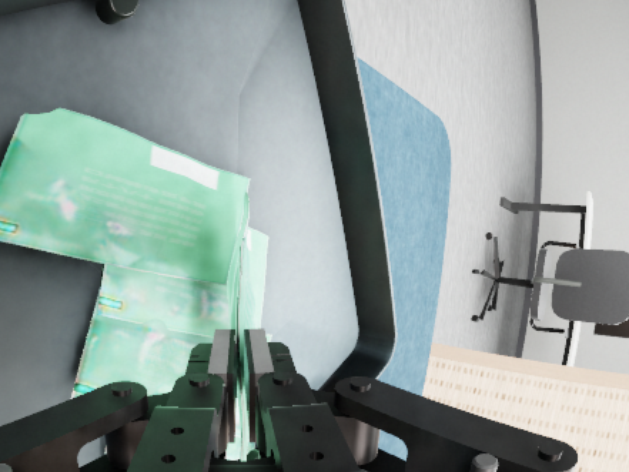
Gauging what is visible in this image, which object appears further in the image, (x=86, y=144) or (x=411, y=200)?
(x=411, y=200)

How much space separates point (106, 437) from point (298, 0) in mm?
249

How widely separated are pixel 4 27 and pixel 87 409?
13.2 centimetres

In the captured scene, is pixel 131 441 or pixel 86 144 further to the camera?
pixel 86 144

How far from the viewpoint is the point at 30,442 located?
7.4 centimetres

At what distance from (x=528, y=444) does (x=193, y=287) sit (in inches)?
6.32

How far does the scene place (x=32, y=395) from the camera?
0.15 metres

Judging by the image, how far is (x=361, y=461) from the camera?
0.350 ft

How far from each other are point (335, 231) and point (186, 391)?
0.699ft

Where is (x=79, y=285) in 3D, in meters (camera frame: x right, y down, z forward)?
(-0.093, 0.021, 0.173)

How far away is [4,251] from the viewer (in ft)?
0.48

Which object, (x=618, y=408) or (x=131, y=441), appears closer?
(x=131, y=441)

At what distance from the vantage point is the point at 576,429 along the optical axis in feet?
2.81

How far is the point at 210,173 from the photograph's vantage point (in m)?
0.22

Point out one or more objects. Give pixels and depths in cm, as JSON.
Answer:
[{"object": "green sachet", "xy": [113, 204], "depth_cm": 16.8}]

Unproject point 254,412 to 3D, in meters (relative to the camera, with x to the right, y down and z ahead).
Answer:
(-0.015, 0.048, 0.120)

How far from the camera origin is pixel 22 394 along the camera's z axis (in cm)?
15.2

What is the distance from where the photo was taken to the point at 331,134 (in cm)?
28.8
